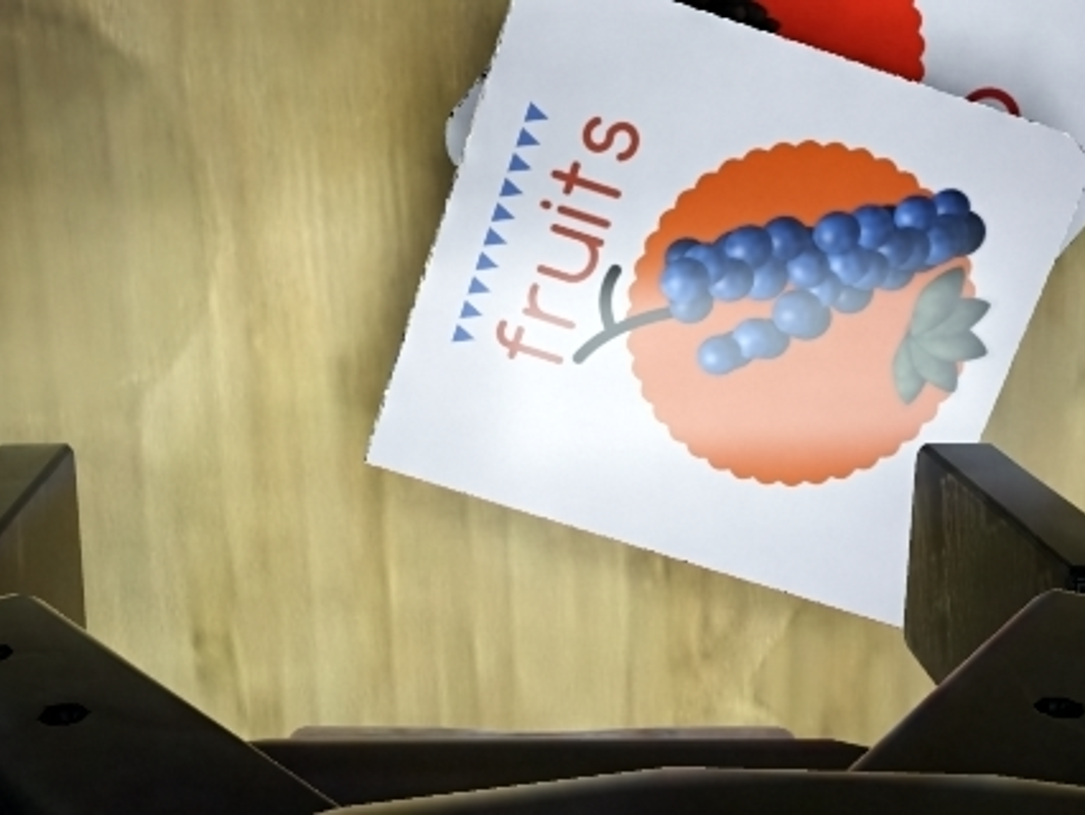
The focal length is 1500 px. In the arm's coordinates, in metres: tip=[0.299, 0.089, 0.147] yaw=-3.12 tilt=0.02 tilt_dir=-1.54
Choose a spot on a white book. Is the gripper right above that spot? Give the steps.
White book: pixel (762, 408)
Spot straight below the gripper: (471, 337)
Gap right in the image ≈ 0.050 m
Gap up in the image ≈ -0.012 m
Image right, in the arm's axes = (cos(yaw), sin(yaw)) = (cos(-3.12), sin(-3.12)) = (-1.000, -0.022)
Image up, in the arm's axes = (-sin(yaw), cos(yaw)) = (0.022, -1.000)
Move = gap right × image right + gap up × image up = 0.050 × (-1.000, -0.022) + (-0.012) × (0.022, -1.000) = (-0.050, 0.011) m
Target = tip + move = (0.299, 0.089) + (-0.050, 0.011) = (0.249, 0.100) m
Distance to move = √((-0.050)² + 0.011²) = 0.051 m
Lined up (within 0.02 m)? 0.051 ≥ 0.02, so no
